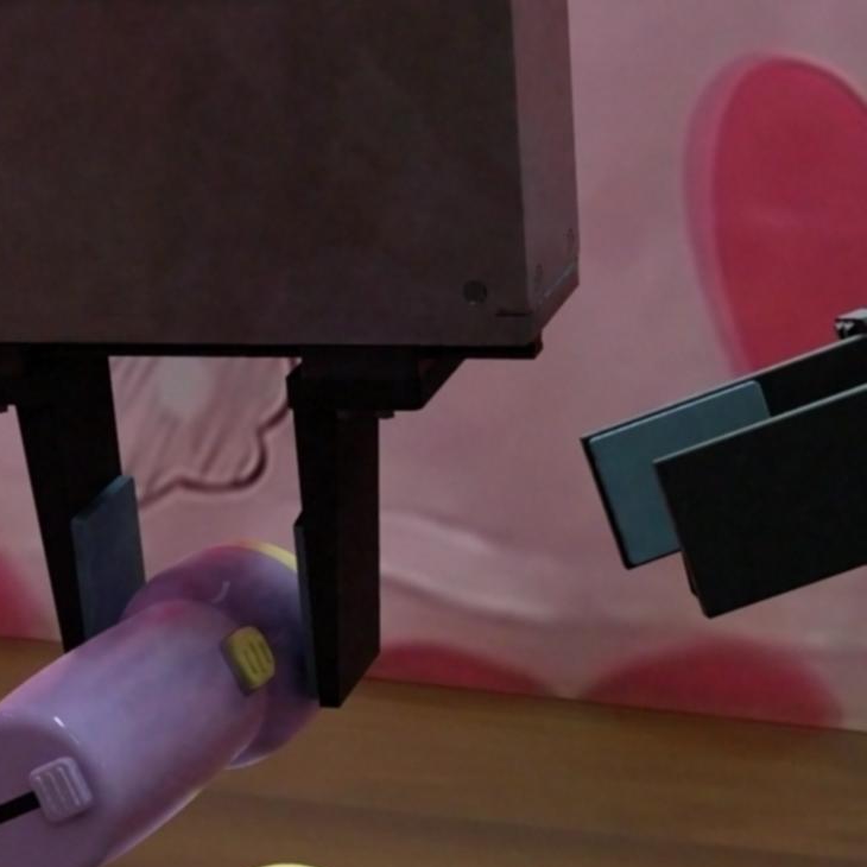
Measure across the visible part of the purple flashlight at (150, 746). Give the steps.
Physical size ≈ 3.6 cm
Opposite edges: (82, 643), (188, 802)
Size in pixels = √((188 − 82)² + (802 − 643)²) = 191 px
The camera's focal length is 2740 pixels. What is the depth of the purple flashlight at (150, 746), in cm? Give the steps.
Distance = focal length × physical size ÷ size in pixels = 2740 × 3.6 ÷ 191 = 51.6 cm
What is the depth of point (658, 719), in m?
0.98
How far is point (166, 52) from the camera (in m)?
0.51
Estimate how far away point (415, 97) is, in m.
0.50
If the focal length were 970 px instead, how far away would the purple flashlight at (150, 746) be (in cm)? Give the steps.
Distance = focal length × physical size ÷ size in pixels = 970 × 3.6 ÷ 191 = 18.3 cm
